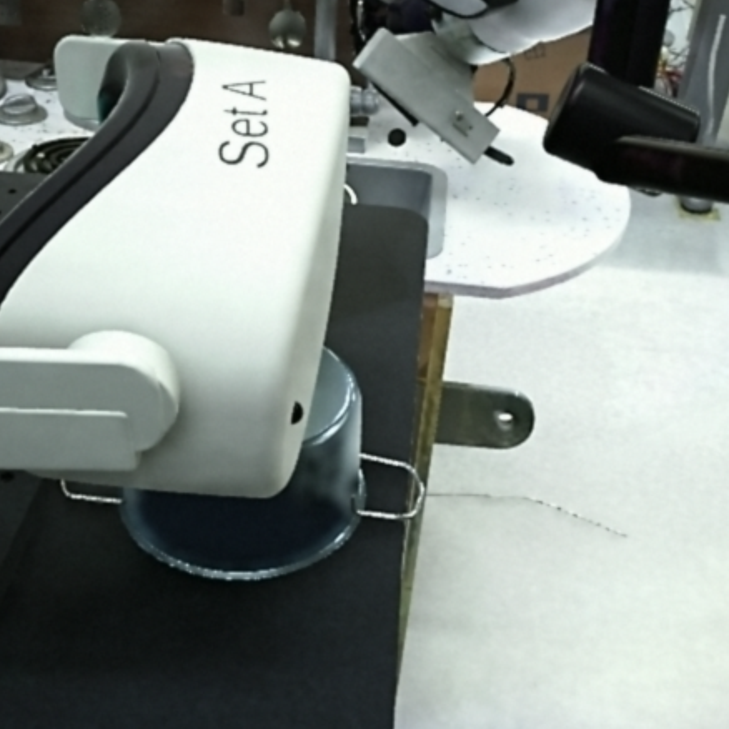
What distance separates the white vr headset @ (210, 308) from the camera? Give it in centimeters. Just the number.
25.1

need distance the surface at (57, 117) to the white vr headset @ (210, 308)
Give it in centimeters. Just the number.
85.4

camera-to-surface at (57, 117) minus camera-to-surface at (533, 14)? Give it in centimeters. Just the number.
27.8

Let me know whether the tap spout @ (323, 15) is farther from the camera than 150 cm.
No.

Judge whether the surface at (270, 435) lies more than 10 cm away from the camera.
Yes.

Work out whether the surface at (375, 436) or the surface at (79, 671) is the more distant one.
surface at (375, 436)

